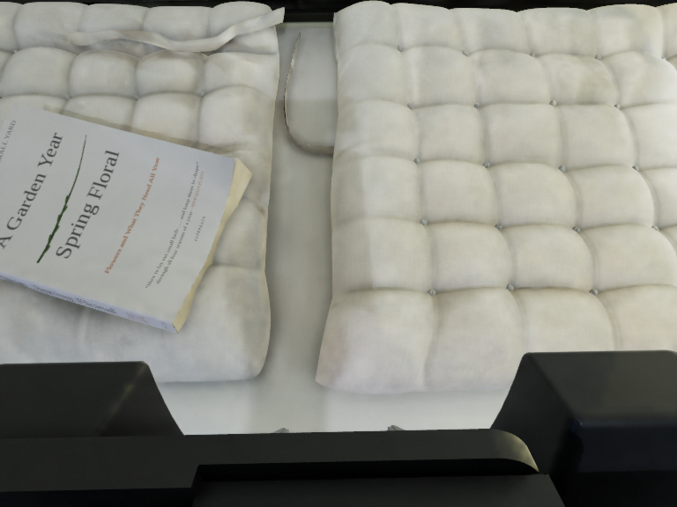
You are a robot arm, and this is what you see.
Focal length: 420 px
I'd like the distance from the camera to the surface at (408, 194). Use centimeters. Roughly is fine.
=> 37 cm.
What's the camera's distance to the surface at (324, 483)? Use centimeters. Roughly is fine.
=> 3 cm.
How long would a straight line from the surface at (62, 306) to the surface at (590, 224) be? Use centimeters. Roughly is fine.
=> 44 cm.
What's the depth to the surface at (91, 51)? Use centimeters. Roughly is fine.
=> 43 cm.
